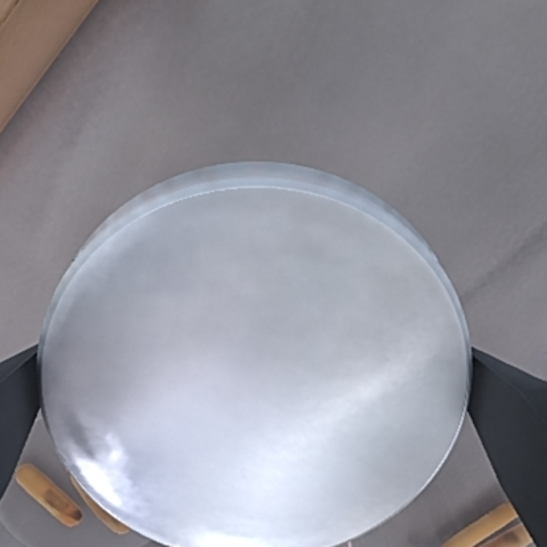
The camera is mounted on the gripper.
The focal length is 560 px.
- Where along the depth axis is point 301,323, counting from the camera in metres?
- 0.111 m
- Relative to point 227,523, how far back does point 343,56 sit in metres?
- 0.051 m
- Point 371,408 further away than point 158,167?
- no
